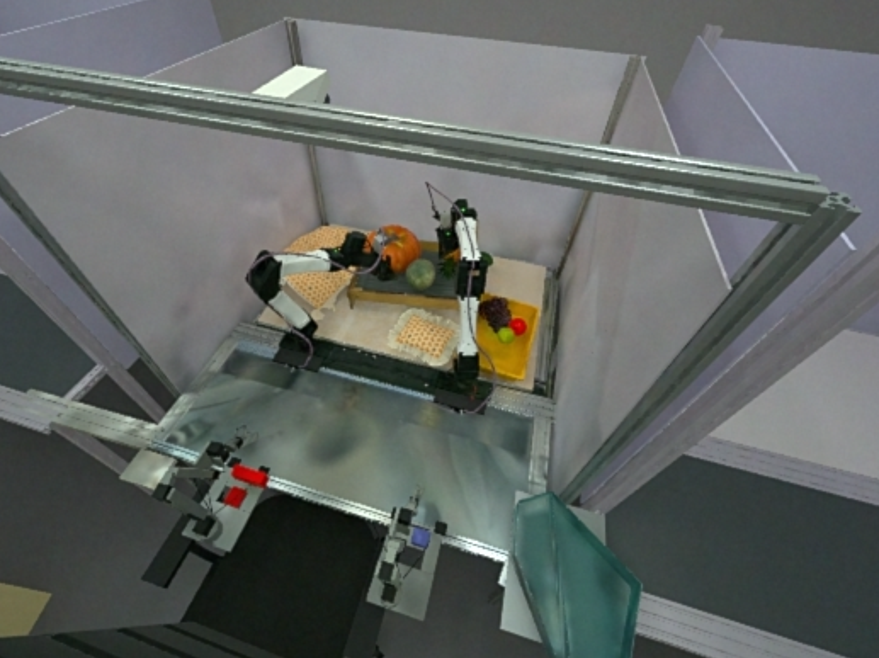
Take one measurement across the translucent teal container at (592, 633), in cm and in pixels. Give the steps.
Real size ≈ 27.2 cm
Edge pixels: (528, 605), (627, 567)
Size in the image = √((627 − 528)² + (605 − 567)²) = 106 px
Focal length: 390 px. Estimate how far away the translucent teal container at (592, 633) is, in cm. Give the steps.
Distance = focal length × real size ÷ size in the image = 390 × 27.2 ÷ 106 = 100.1 cm
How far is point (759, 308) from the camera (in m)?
0.509
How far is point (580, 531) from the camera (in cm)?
107.8
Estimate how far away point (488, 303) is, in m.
1.562
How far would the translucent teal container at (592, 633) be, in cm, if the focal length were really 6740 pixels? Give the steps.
Distance = focal length × real size ÷ size in the image = 6740 × 27.2 ÷ 106 = 1729.5 cm
